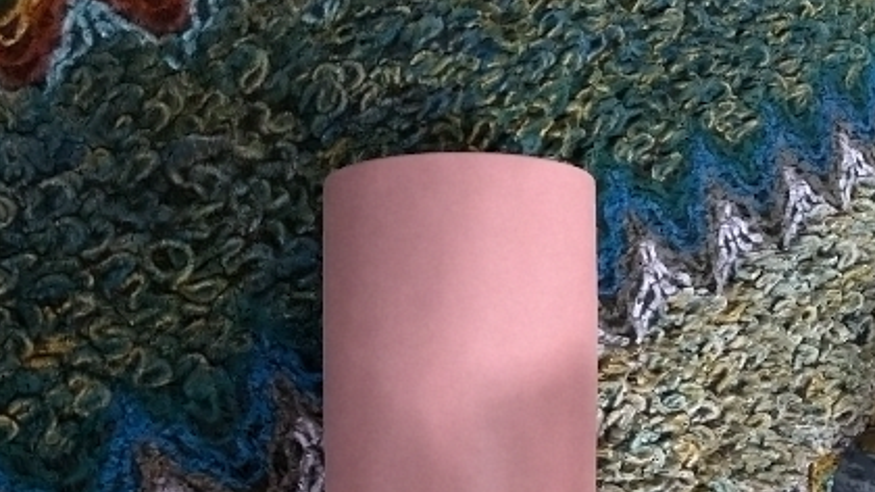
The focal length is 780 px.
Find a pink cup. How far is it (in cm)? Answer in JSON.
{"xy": [496, 459], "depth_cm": 15.7}
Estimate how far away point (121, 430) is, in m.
0.193
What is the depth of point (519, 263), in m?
0.158
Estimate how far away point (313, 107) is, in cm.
20.9
